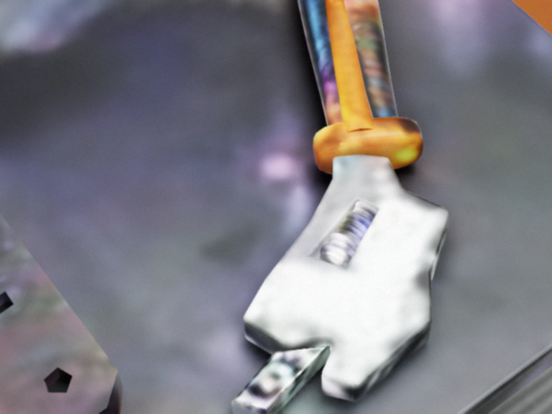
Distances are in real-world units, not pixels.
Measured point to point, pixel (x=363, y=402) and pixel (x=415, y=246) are 1.5in apart.
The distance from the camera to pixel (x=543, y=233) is 11.8in.
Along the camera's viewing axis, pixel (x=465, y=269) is 11.6in out.
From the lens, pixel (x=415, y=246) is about 11.3in away.
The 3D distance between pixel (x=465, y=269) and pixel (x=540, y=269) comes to 0.7in.
